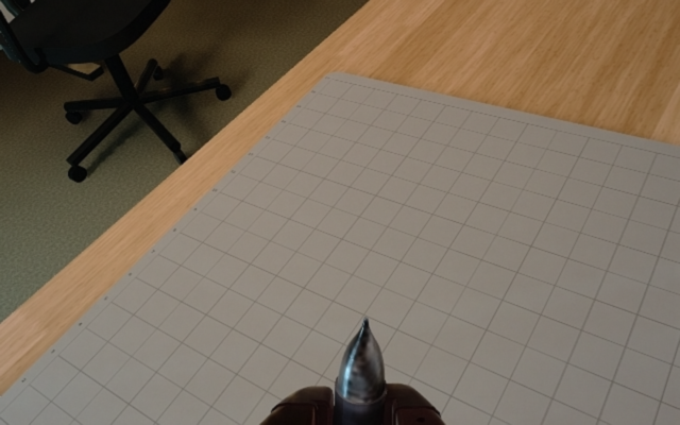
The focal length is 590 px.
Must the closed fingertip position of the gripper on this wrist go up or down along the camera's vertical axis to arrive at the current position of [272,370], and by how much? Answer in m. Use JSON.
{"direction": "down", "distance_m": 0.062}

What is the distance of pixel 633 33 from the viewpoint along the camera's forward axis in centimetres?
57.4

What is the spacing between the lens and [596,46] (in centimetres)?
57.0

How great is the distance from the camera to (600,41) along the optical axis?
22.59 inches

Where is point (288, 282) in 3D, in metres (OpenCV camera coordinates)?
(-0.037, 0.050, 0.429)

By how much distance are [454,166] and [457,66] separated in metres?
0.150

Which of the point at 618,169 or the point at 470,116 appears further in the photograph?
the point at 470,116

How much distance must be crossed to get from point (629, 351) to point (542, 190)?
0.141 metres

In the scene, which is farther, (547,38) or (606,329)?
(547,38)

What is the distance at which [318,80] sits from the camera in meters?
0.611

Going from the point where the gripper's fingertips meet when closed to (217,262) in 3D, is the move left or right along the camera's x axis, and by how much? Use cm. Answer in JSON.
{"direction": "left", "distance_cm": 9.0}

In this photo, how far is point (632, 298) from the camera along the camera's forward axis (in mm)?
373

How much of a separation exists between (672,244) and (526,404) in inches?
6.15

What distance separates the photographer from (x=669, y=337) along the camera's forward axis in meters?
0.351

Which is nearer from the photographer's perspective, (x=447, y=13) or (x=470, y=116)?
(x=470, y=116)

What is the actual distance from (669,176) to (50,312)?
476 mm

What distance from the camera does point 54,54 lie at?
1.699m

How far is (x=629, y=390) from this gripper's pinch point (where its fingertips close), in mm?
271

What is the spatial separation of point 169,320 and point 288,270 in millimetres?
92

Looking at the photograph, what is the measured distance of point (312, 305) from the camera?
411mm

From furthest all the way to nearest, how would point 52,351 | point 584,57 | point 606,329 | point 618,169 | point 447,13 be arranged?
point 447,13, point 584,57, point 618,169, point 52,351, point 606,329

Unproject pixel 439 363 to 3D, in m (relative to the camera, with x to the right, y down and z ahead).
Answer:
(0.061, 0.093, 0.364)

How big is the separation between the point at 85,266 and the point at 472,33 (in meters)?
0.441

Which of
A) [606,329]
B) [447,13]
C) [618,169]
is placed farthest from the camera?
[447,13]

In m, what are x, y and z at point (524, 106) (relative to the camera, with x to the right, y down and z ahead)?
(0.164, -0.094, 0.526)

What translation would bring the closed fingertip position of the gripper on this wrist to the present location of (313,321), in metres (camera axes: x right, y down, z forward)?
(-0.013, 0.034, 0.273)

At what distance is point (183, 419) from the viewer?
368mm
